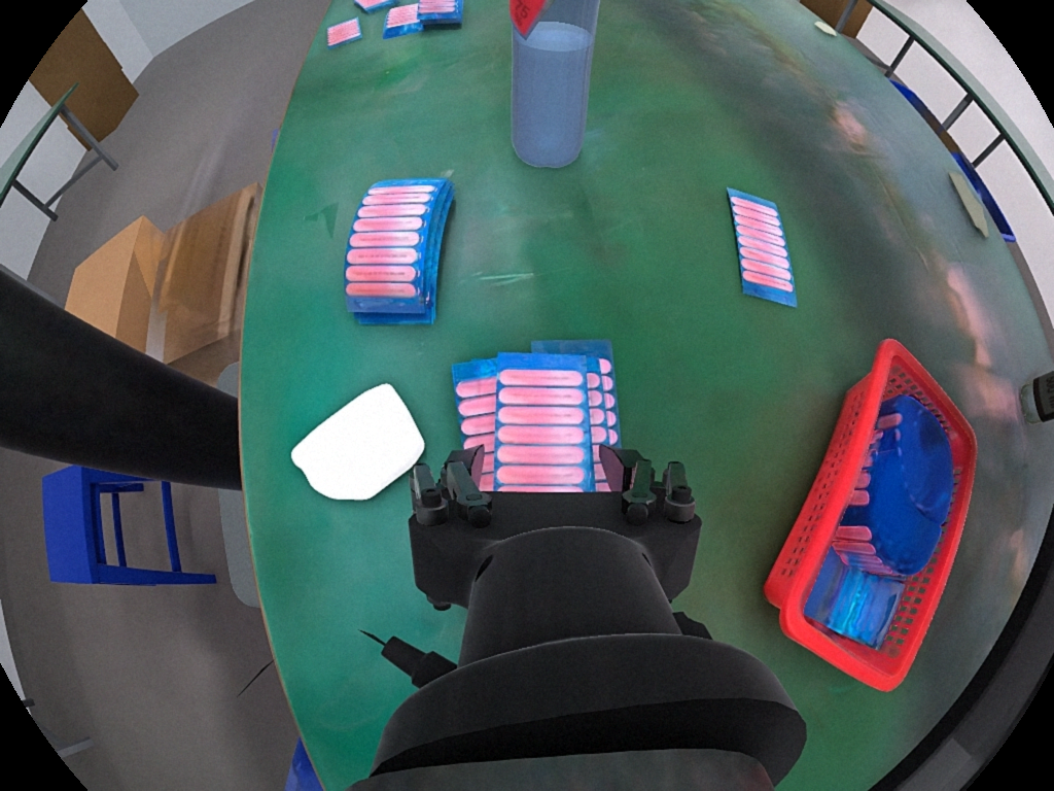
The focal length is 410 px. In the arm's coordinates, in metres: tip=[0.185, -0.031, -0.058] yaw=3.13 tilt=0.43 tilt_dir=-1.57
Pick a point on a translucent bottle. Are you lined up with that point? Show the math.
Translucent bottle: at (557, 81)
Where the gripper would land: (541, 450)
Error right in the image: about 0.011 m
Error up in the image: about 0.238 m
Image right, in the arm's axes = (cos(yaw), sin(yaw)) = (cos(3.13), sin(3.13)) = (-1.000, 0.012)
Image up, in the arm's axes = (-sin(yaw), cos(yaw)) = (-0.012, -1.000)
Move = error right * image right + error up * image up = 0.011 * (-1.000, 0.012) + 0.238 * (-0.012, -1.000) = (-0.014, -0.238) m
New position = tip + move = (0.185, -0.031) + (-0.014, -0.238) = (0.171, -0.269) m
Distance to move = sqrt((-0.014)^2 + (-0.238)^2) = 0.238 m
Lined up (within 0.02 m)? 0.238 >= 0.02, so no
